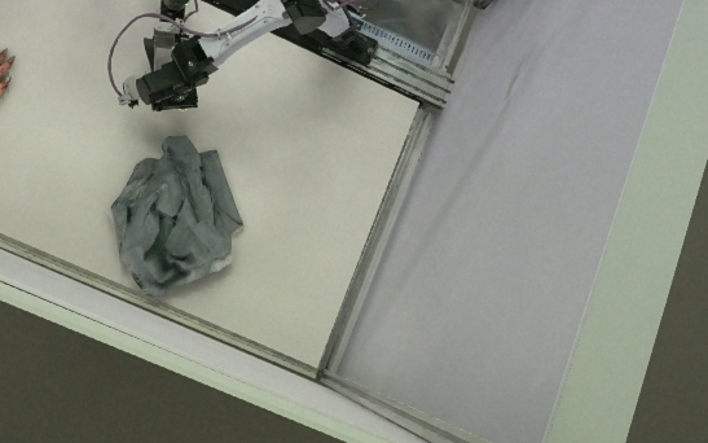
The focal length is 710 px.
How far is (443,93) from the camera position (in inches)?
72.82

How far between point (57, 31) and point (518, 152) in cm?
113.1

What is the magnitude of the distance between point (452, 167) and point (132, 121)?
29.78 inches

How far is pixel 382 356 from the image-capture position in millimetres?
1428

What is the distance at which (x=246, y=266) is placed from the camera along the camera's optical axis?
5.506 feet

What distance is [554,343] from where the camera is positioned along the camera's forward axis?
0.810 metres

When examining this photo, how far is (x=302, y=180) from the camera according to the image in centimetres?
173.4

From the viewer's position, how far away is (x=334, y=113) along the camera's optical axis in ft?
5.819

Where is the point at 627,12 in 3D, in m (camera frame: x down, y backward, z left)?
(-0.292, -1.002, -0.381)

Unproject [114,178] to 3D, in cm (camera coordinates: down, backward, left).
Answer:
(-10.1, -163.4, 55.9)

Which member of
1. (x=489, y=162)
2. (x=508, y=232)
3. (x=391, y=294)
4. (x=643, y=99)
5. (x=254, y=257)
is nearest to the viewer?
(x=643, y=99)

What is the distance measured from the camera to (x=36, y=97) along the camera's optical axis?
161.7cm

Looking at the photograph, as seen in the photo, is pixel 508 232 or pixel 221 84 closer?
pixel 508 232

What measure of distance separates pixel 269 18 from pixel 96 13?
57.5 cm

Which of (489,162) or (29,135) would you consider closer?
(489,162)

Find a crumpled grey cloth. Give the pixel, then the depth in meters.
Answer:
[166,222], 1.566 meters

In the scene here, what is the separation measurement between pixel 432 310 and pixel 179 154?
709mm

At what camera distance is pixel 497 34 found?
164.9cm
